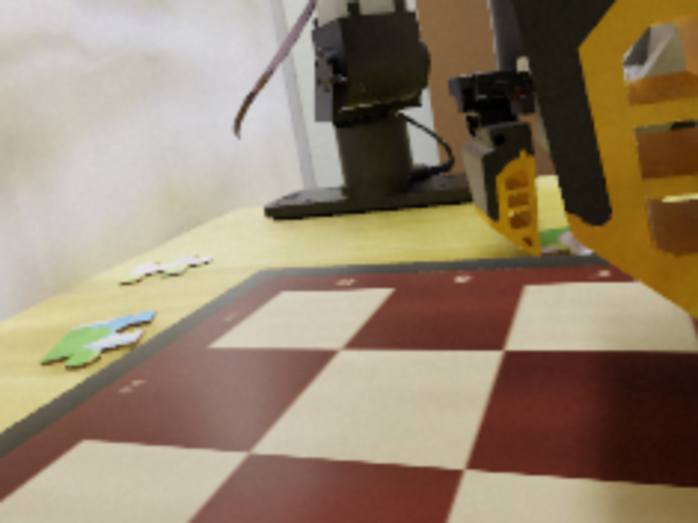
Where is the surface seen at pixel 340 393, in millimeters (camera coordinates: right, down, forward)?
(1, 23, 118)

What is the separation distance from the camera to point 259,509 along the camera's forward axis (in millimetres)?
92

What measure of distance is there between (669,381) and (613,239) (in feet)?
0.111

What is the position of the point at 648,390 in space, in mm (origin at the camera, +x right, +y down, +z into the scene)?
(50, 20, 96)

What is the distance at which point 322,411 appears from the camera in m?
0.113

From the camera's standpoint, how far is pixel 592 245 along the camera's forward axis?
0.261 feet

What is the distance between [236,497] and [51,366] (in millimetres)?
234

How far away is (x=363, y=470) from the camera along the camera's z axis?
9.4cm

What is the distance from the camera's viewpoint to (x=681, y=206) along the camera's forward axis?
0.096 meters

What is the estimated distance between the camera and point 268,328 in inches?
6.22

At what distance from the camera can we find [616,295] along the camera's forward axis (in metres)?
0.132

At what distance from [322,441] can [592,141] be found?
0.064 meters

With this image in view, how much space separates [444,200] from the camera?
46.2 centimetres

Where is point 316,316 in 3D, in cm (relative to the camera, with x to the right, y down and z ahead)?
(-0.5, 1.2, 15.9)

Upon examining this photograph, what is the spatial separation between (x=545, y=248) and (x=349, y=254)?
127 mm

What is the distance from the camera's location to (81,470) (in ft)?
0.370
